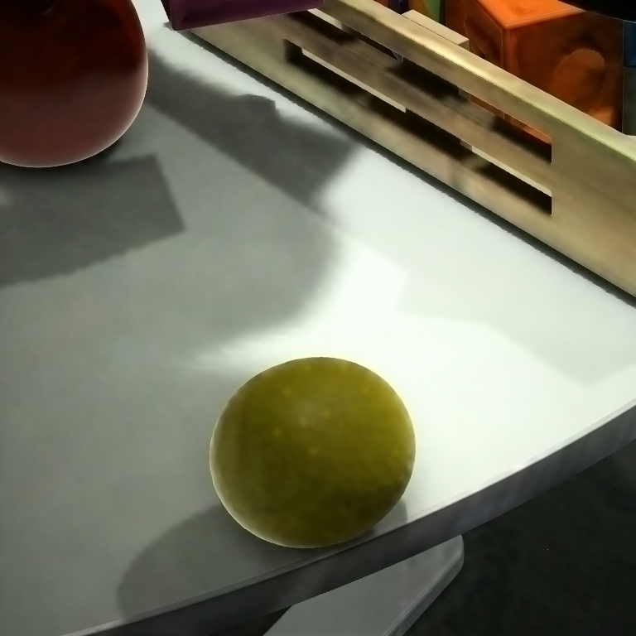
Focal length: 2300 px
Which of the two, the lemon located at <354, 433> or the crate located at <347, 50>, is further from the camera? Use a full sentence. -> As for the lemon located at <354, 433> and the crate located at <347, 50>, the farther away is the crate.
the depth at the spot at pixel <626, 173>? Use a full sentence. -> The distance between the lens and the spot at pixel <626, 173> is 28.9 in.
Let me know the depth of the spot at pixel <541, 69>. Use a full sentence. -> The estimated depth of the spot at pixel <541, 69> from the camera is 32.1 in.
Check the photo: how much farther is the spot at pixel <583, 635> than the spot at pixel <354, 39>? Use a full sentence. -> With the spot at pixel <354, 39> set to zero depth, the spot at pixel <583, 635> sits at 33.7 in.
